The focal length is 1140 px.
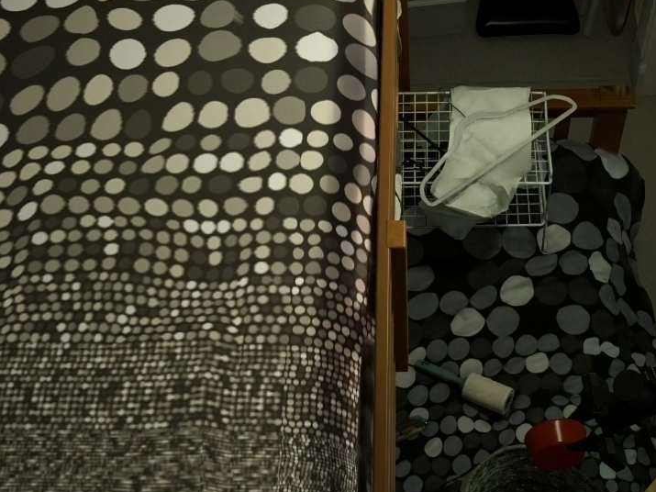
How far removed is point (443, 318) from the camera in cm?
271.8

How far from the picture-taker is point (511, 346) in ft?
8.708

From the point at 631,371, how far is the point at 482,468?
1.326ft

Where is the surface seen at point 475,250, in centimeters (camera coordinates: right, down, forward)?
(36.1, 1.0, 279.1)

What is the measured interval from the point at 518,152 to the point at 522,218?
36.6 centimetres

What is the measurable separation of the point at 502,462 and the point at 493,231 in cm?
72.0

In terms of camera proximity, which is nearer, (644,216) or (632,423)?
(632,423)

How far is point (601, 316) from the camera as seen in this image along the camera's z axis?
271.8 cm

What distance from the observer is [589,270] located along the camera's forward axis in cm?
278.2

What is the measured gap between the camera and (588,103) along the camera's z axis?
113.14 inches

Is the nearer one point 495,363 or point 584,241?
point 495,363

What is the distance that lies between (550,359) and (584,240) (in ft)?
1.184

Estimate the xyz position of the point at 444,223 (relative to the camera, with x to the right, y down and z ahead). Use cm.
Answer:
(27.0, -5.2, 264.3)

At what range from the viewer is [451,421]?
2559mm

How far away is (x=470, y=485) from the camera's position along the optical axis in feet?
7.287

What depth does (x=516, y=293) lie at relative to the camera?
107.97 inches

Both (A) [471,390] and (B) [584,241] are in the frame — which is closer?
(A) [471,390]

